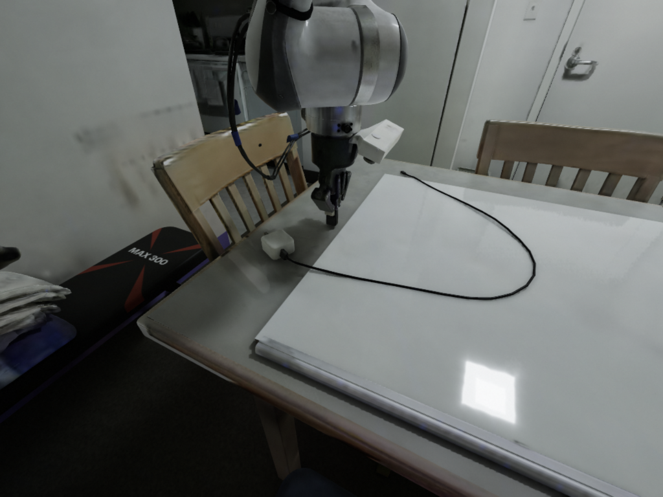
Operator: Looking at this photo, would you say the chair seen at (x=208, y=162) is nearer to the camera than the phone charger seen at (x=277, y=237)?
Robot: No
Operator: Range to pixel (x=547, y=375)?
Robot: 32.2 centimetres
Operator: closer to camera: the black charging cable seen at (x=392, y=284) or the grey cloth seen at (x=10, y=336)?
Robot: The black charging cable
Operator: From the camera, how far is pixel (x=634, y=380)?
Robot: 31.9 centimetres
Operator: Please tell me the depth of the white towel seen at (x=28, y=292) as seen from the camera.
Robot: 70.1 centimetres
